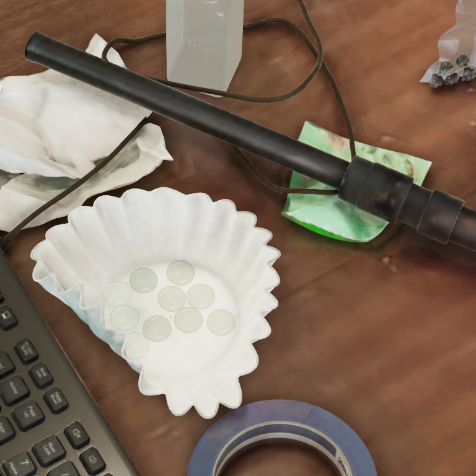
**please estimate depth for the blue tape roll near (318, 421)
Answer in cm. Just the number.**
89.5

**Estimate the glass drop near (170, 298)'s real width, not how big it looks in the image. Answer in cm. Just the number.**
1.8

**What's the depth to the glass drop near (170, 298)? Answer in cm. Just the number.**
95.7

**what is distance of the long black rod near (387, 199) to the camera
Answer in cm. Just the number.**
96.1

